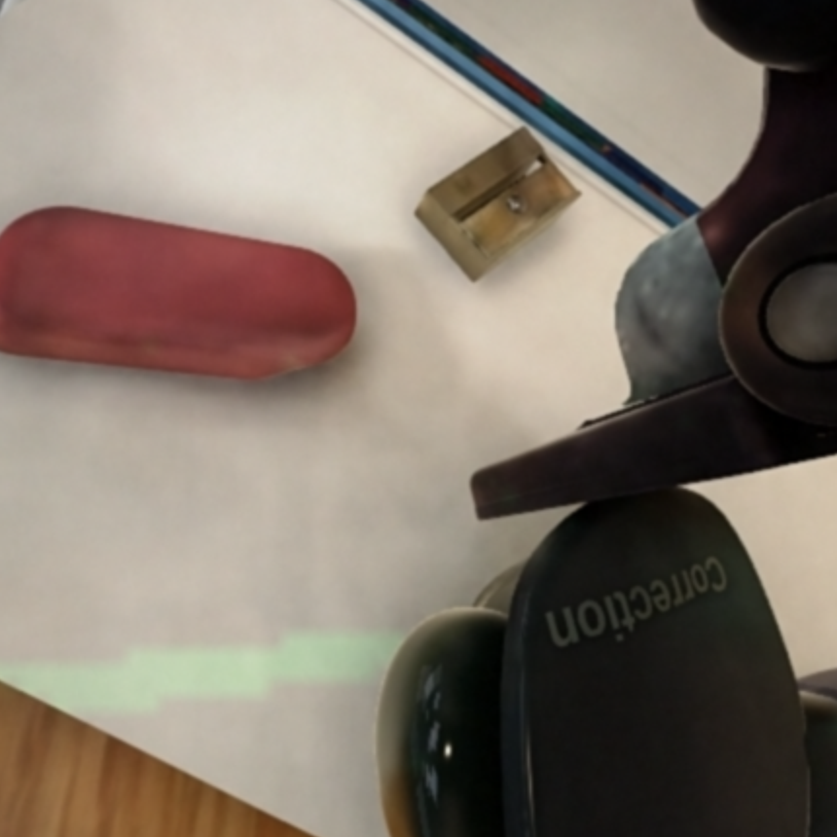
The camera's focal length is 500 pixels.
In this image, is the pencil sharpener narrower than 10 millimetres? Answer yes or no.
no

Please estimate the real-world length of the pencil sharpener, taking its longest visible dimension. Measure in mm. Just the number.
31

